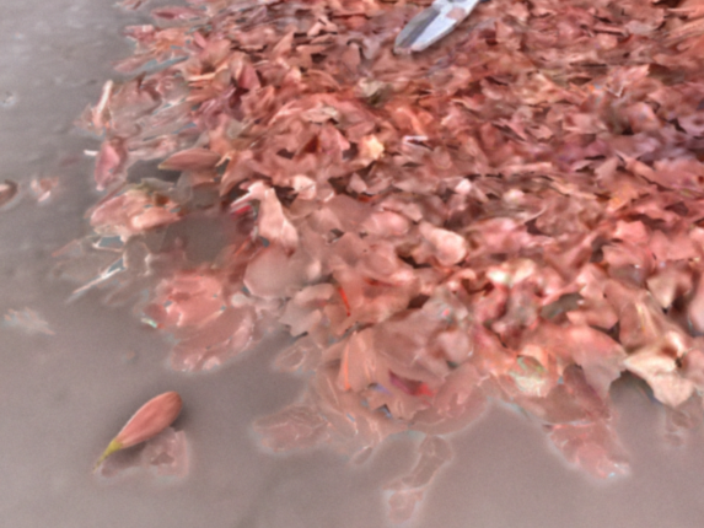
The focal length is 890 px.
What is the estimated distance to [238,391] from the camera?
0.325 m

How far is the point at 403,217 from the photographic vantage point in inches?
14.21

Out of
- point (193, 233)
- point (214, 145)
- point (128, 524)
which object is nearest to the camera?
point (128, 524)

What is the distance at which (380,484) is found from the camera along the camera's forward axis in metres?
0.293

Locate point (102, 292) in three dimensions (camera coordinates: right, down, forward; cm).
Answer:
(-10.2, 1.2, 36.8)

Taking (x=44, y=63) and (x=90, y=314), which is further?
(x=44, y=63)

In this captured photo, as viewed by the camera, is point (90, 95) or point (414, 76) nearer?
point (414, 76)

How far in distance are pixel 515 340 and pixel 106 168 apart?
0.697 ft

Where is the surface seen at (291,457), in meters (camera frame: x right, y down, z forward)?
(-0.020, 0.066, 0.303)

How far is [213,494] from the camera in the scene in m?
0.295

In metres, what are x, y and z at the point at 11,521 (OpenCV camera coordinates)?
(-0.111, 0.084, 0.294)

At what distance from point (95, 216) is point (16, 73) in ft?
0.482

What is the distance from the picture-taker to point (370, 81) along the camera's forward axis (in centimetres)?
43.0

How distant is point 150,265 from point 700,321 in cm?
21.8

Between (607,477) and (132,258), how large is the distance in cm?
20.9

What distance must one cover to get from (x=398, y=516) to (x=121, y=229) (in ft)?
0.615

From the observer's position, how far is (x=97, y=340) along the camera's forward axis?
34.9 cm

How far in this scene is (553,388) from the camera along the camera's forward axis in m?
0.314

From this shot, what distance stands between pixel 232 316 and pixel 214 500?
3.20 inches

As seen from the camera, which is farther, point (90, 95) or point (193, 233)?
point (90, 95)

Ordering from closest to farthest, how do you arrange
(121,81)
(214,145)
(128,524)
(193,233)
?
(128,524) < (193,233) < (214,145) < (121,81)

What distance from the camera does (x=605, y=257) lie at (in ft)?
1.078

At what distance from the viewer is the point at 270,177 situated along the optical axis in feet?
1.306
